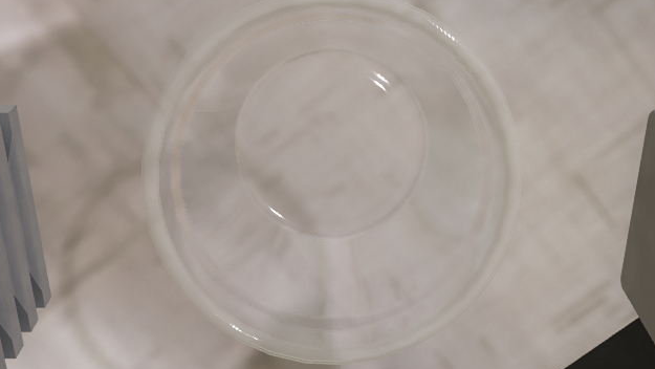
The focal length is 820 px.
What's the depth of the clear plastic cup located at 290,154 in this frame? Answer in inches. 5.3 in.
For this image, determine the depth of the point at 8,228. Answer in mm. Estimated at 70 mm.
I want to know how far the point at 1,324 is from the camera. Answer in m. Estimated at 0.069 m.
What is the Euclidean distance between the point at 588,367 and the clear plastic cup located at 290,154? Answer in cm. 58.3 cm
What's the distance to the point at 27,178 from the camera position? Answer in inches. Roughly 2.9 in.
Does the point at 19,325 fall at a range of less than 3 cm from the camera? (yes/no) no
